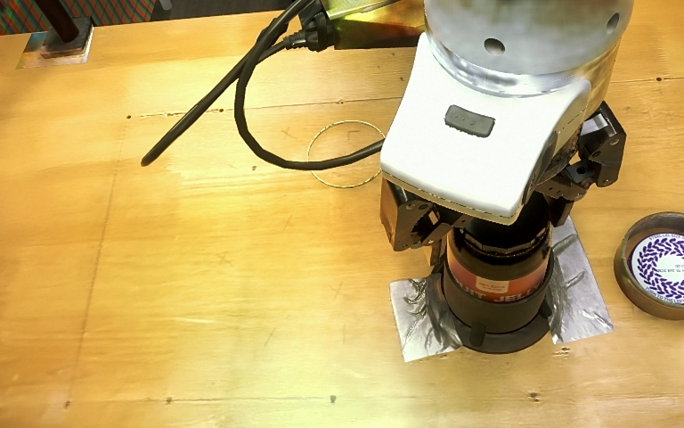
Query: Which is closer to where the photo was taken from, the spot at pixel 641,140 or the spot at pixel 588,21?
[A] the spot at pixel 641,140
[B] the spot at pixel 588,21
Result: B
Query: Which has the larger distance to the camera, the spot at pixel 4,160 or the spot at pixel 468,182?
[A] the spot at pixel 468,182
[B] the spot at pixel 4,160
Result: B
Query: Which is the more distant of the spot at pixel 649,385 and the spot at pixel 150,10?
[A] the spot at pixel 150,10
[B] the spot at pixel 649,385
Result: A
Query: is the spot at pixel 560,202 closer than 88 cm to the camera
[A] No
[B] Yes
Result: B
